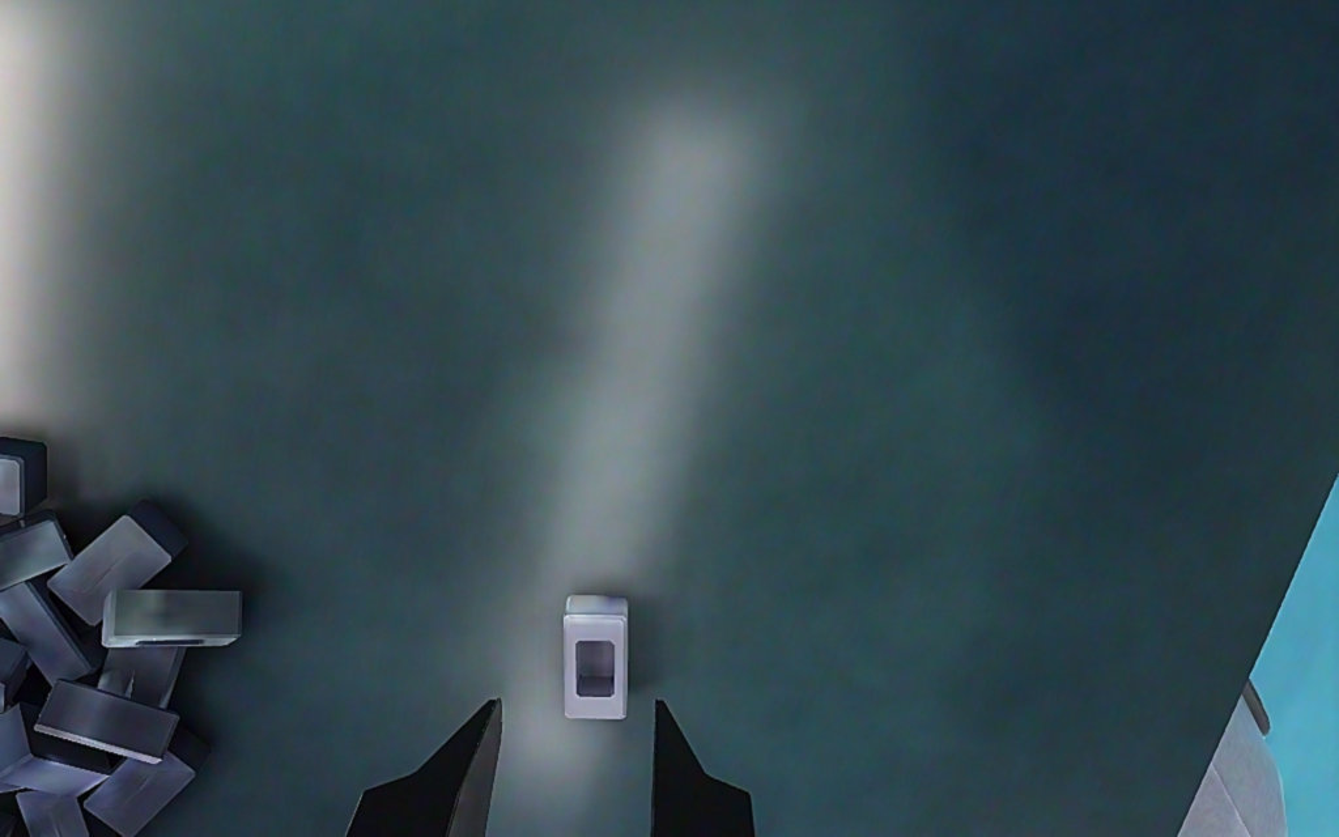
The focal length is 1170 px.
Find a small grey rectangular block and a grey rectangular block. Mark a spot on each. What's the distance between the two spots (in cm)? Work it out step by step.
Small grey rectangular block: pixel (587, 624), depth ≈ 19.4 cm
Grey rectangular block: pixel (119, 727), depth ≈ 18.7 cm
Difference in the image plane ≈ 7.6 cm
Depth difference = 19.4 - 18.7 = 0.7 cm
Straight-line distance = √(difference in the image plane² + depth difference²) = √(7.6² + 0.7²) = 7.6 cm
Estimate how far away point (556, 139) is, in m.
0.178
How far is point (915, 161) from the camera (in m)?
0.179
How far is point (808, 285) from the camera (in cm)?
18.5
